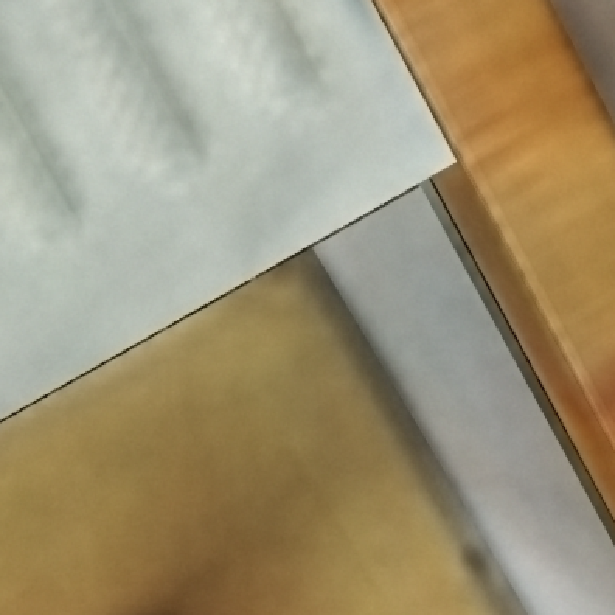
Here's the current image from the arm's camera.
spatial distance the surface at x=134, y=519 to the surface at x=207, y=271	10 centimeters
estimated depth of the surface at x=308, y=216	11 centimeters
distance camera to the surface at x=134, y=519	19 centimeters
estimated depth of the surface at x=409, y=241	14 centimeters
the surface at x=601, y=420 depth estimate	11 centimeters
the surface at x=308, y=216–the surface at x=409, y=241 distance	4 centimeters
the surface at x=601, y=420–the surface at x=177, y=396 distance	11 centimeters
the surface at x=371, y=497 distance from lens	19 centimeters
